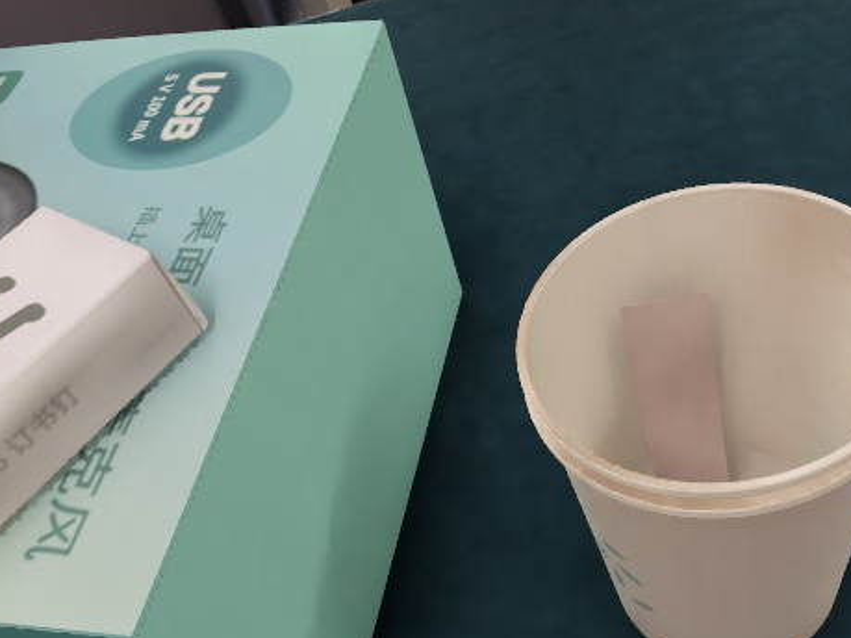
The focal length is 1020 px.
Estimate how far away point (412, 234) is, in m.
0.28
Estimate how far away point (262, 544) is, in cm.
19.6
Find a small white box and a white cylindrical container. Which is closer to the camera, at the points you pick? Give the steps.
Small white box: pixel (56, 297), depth ≈ 18.0 cm
White cylindrical container: pixel (811, 451), depth ≈ 23.8 cm
Compare the depths: 18.0 < 23.8
Closer: small white box
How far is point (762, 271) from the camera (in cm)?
21.2
